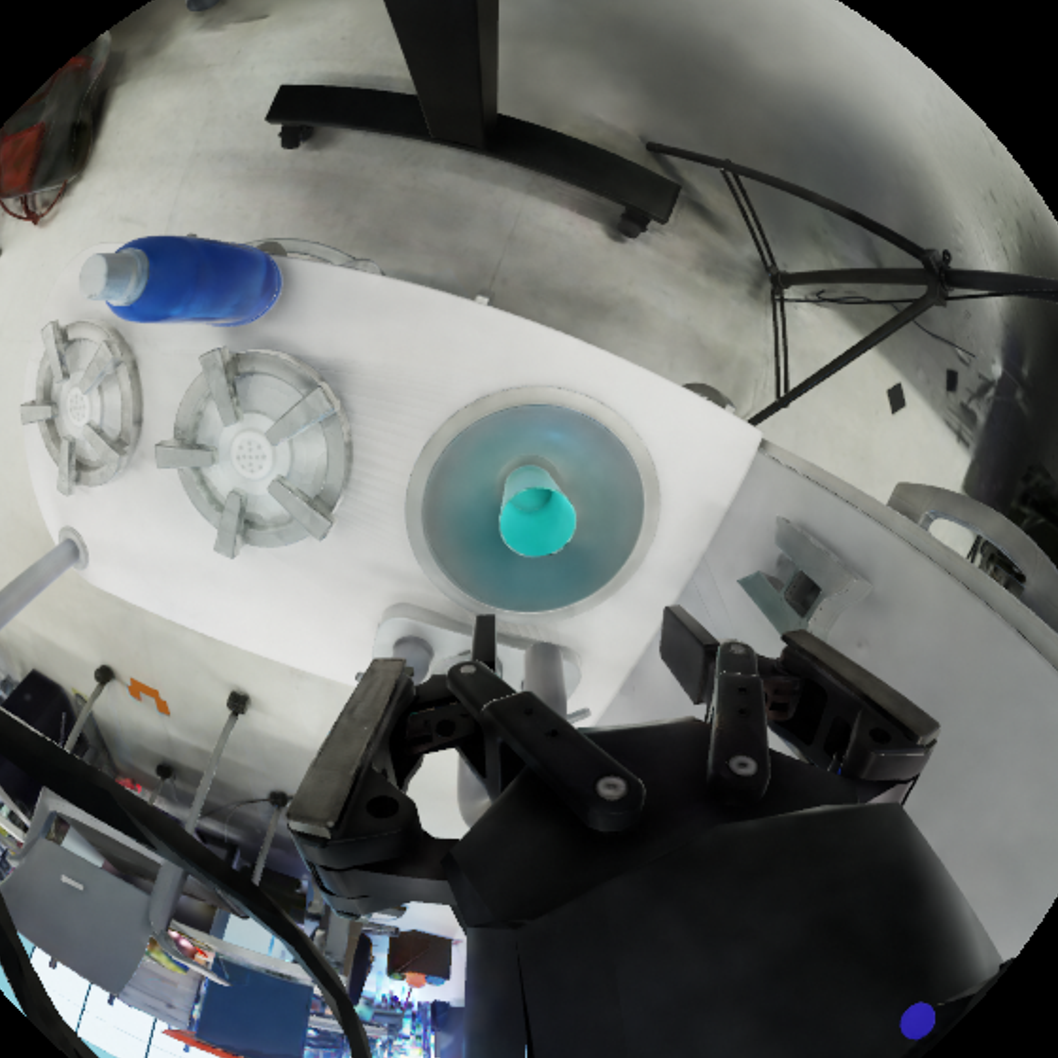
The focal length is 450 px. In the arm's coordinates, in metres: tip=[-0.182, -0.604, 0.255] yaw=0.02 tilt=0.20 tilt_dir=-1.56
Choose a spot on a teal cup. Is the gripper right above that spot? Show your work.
Teal cup: pixel (535, 511)
Where the gripper would land: (535, 479)
Error right in the image ≈ 0.000 m
Error up in the image ≈ -0.026 m
Image right, in the arm's axes = (cos(yaw), sin(yaw)) = (cos(0.02), sin(0.02)) = (1.000, 0.020)
Image up, in the arm's axes = (-sin(yaw), cos(yaw)) = (-0.020, 1.000)
Move = error right × image right + error up × image up = 0.000 × (1.000, 0.020) + (-0.026) × (-0.020, 1.000) = (0.001, -0.026) m
Goal = tip + move = (-0.182, -0.604) + (0.001, -0.026) = (-0.181, -0.630) m
Distance to move = √(0.001² + (-0.026)²) = 0.026 m
Lined up (within 0.02 m)? 0.026 ≥ 0.02, so no
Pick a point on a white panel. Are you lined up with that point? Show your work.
White panel: pixel (909, 509)
Where the gripper would land: (535, 479)
Error right in the image ≈ 0.182 m
Error up in the image ≈ 0.043 m (measured in the arm's xy plane; from this camera angle, the point appears below the landing spot)
Image right, in the arm's axes = (cos(yaw), sin(yaw)) = (cos(0.02), sin(0.02)) = (1.000, 0.020)
Image up, in the arm's axes = (-sin(yaw), cos(yaw)) = (-0.020, 1.000)
Move = error right × image right + error up × image up = 0.182 × (1.000, 0.020) + 0.043 × (-0.020, 1.000) = (0.181, 0.047) m
Goal = tip + move = (-0.182, -0.604) + (0.181, 0.047) = (-0.001, -0.557) m
Distance to move = √(0.181² + 0.047²) = 0.187 m
Lined up (within 0.02 m)? 0.187 ≥ 0.02, so no
